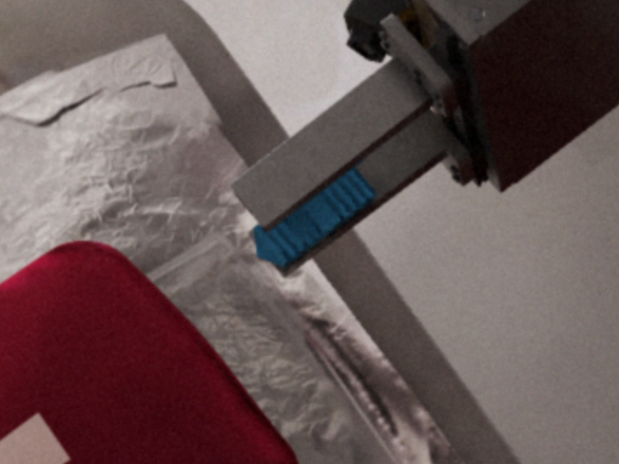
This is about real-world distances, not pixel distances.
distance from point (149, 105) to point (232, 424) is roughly 0.7 ft
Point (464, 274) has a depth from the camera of 8.1 ft.
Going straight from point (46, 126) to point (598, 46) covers 0.9 ft.
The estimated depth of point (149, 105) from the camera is 5.4 ft.
